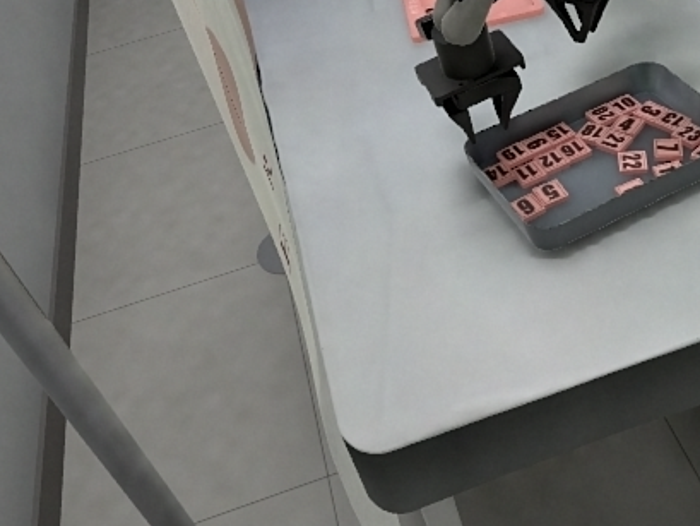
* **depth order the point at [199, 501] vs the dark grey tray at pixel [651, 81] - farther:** point at [199, 501]
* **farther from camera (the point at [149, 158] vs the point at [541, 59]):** point at [149, 158]
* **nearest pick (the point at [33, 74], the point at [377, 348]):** point at [377, 348]
